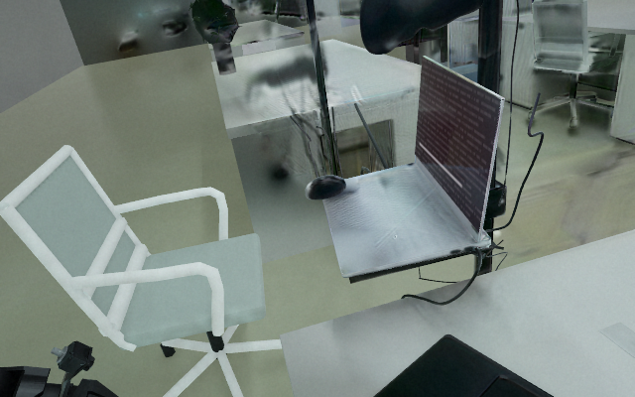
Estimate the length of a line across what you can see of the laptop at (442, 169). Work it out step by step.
Real size: about 34.5 cm
Edge pixels: (371, 272), (496, 93)
Size in the image = sqrt((496 - 371)^2 + (272 - 93)^2) = 218 px
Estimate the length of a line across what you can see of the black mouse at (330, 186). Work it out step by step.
Real size: about 9.5 cm
Edge pixels: (305, 191), (346, 183)
Size in the image = sqrt((346 - 305)^2 + (191 - 183)^2) = 42 px
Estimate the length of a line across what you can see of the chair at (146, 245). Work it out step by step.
Real size: about 94.5 cm
Edge pixels: (62, 146), (237, 352)
Size in the image = sqrt((237 - 62)^2 + (352 - 146)^2) = 270 px
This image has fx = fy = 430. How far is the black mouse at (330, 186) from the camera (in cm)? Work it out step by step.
Depth = focal length * real size / size in the image = 430 * 9.5 / 42 = 97.3 cm
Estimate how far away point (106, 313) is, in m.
1.279
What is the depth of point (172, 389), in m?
1.533
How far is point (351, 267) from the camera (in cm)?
75.0
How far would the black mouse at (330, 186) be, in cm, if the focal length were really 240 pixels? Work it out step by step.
Depth = focal length * real size / size in the image = 240 * 9.5 / 42 = 54.3 cm
